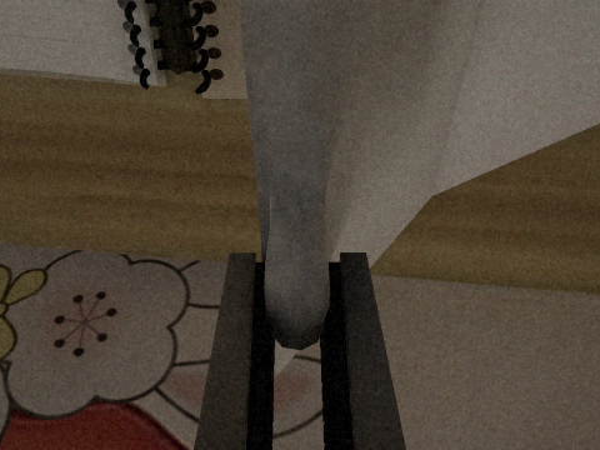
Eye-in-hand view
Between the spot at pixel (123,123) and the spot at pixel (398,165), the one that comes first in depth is the spot at pixel (398,165).
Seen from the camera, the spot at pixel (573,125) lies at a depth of 23.5 cm.
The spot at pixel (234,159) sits 30.2 cm from the camera.
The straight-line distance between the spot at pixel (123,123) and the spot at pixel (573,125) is 17.1 cm.
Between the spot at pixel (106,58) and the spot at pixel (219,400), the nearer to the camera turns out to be the spot at pixel (219,400).
